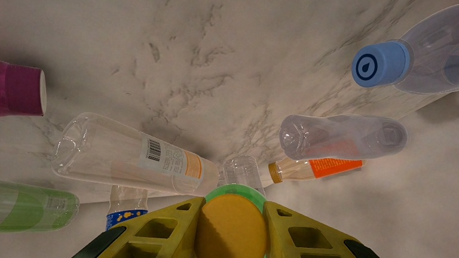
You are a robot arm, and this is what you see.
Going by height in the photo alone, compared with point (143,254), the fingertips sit higher.
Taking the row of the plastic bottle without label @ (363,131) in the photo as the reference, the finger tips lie below it.
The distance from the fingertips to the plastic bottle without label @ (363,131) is 22 cm.
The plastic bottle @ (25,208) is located 31 cm from the end effector's fingertips.
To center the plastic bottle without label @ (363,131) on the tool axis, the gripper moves 16 cm right and 3 cm down.
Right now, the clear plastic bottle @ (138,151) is 12 cm from the gripper tips.
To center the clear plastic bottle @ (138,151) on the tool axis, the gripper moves 9 cm left and 2 cm down.
